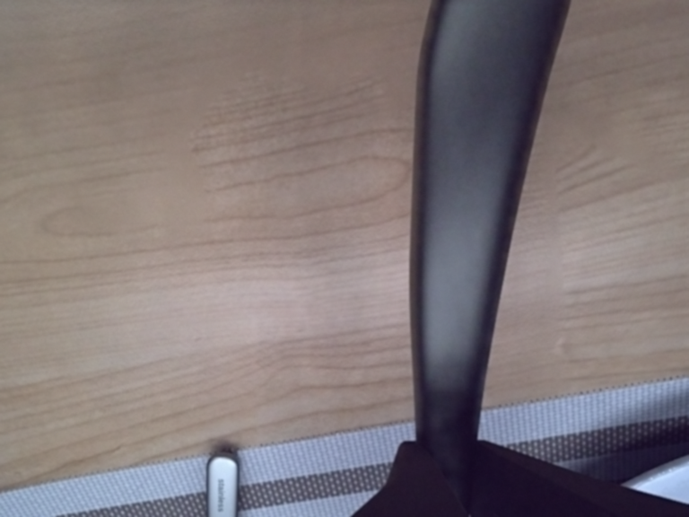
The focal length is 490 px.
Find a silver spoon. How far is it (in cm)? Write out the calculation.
Location: (226, 497)
Edge pixels: (206, 484), (239, 484)
Span in pixels = 239 - 206 = 33 px
True span ~ 1.1 cm
Depth = focal length * true span / span in pixels = 490 * 1.1 / 33 = 16.3 cm
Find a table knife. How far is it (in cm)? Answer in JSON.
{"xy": [457, 295], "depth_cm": 7.5}
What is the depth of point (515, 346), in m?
0.152
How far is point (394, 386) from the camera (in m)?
0.157
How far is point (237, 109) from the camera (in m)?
0.128
